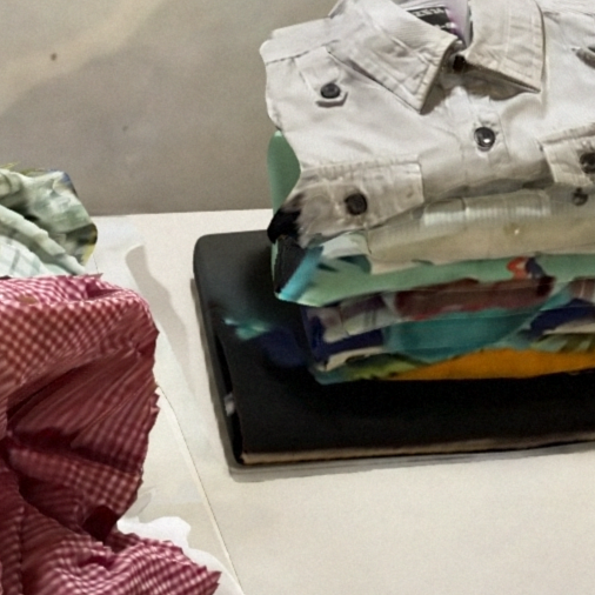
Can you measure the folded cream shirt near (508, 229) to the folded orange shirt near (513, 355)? Looks like 9 cm.
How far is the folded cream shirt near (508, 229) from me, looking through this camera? About 149 cm from the camera.
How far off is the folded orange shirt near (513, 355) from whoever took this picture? 155 cm or so.
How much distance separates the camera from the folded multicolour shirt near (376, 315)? Depth: 151 cm.
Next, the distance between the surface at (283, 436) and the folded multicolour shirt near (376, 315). Somewhere around 9 cm.
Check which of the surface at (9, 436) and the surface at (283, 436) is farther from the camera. The surface at (283, 436) is farther.
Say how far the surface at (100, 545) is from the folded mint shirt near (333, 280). I'd say 36 cm.
